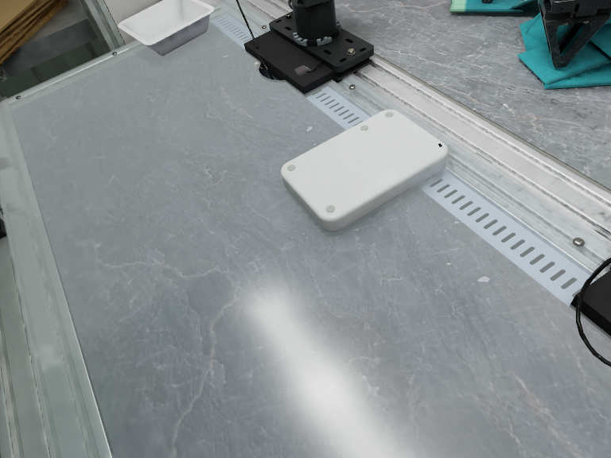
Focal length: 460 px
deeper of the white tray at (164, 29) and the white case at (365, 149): The white tray
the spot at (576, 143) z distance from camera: 514 mm
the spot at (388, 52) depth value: 688 mm
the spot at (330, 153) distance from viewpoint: 524 mm
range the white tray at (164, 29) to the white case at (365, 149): 552 mm
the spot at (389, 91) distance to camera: 629 mm
